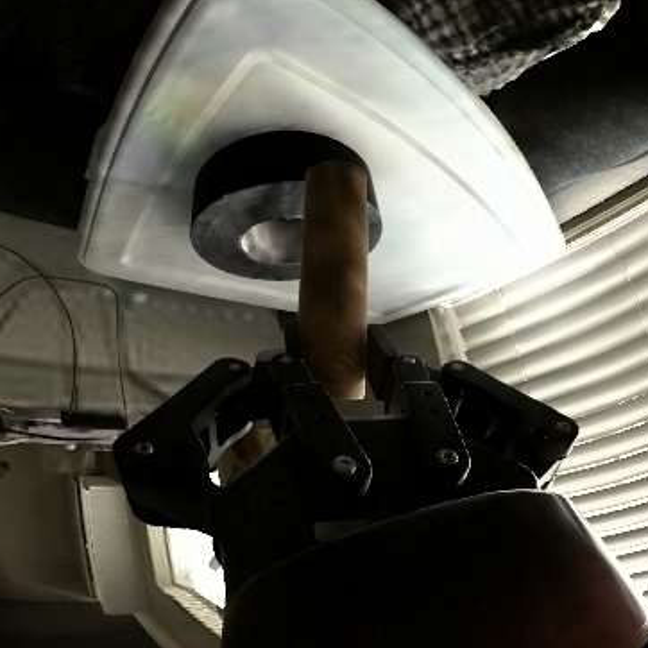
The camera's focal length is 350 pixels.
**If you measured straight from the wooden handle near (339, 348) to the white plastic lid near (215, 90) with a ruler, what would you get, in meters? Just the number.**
0.163

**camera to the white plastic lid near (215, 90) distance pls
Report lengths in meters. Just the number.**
0.168

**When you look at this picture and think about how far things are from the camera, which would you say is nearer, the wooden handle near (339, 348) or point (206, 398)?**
point (206, 398)

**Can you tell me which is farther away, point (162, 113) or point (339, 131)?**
point (339, 131)

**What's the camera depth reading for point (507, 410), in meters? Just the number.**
0.106

